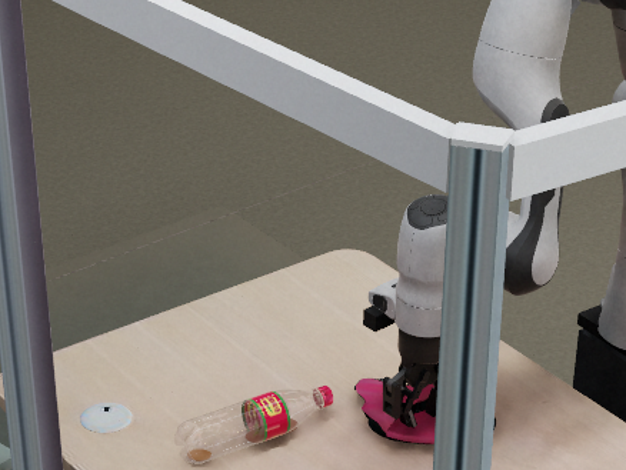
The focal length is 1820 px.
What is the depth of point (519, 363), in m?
2.74
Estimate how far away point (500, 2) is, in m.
2.34
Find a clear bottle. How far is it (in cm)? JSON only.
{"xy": [260, 427], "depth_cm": 255.5}
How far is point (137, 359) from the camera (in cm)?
278.6
